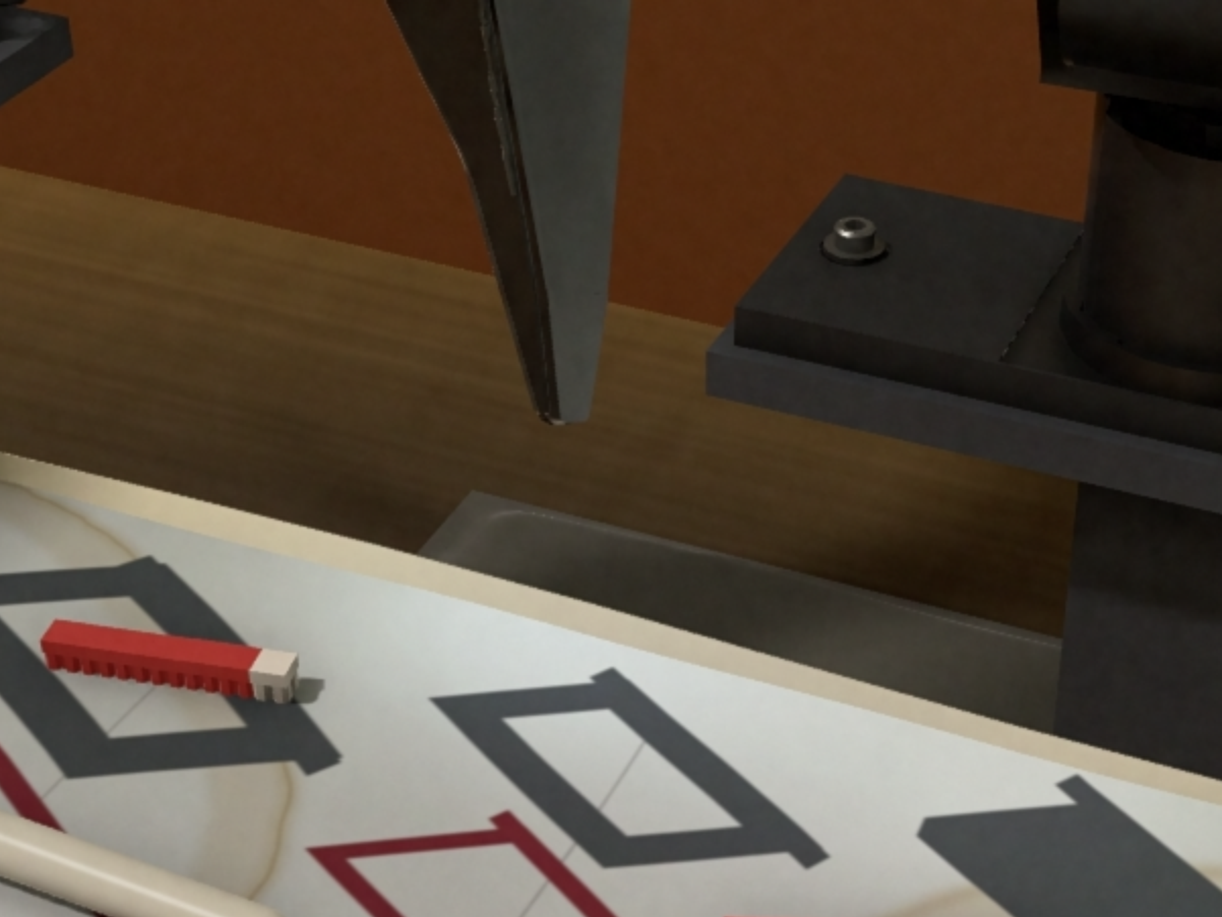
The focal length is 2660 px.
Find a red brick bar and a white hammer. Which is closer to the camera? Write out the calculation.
Red brick bar: pixel (251, 682), depth ≈ 51.2 cm
White hammer: pixel (86, 885), depth ≈ 45.9 cm
Comparison: 45.9 < 51.2
Answer: white hammer
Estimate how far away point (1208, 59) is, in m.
0.533
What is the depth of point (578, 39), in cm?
28.9
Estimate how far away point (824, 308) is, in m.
0.618
